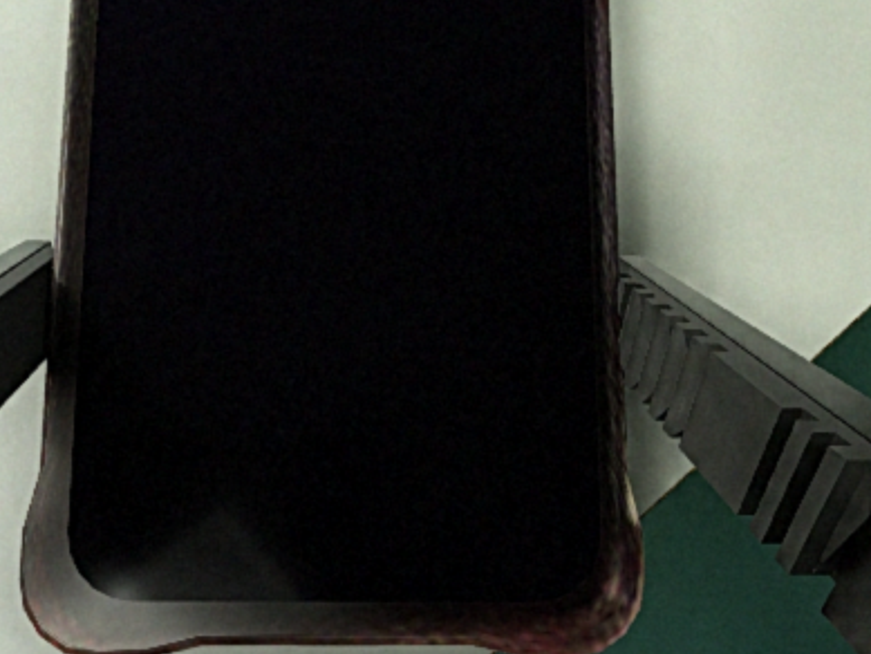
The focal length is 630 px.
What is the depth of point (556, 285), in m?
0.087
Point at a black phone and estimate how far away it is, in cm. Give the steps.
Location: (363, 195)
Opposite edges: (49, 309), (617, 309)
Apparent size = 617 - 49 = 568 px
Physical size ≈ 7.7 cm
Depth = focal length * physical size / apparent size = 630 * 7.7 / 568 = 8.5 cm
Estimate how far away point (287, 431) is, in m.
0.083
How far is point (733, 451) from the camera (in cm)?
6.2
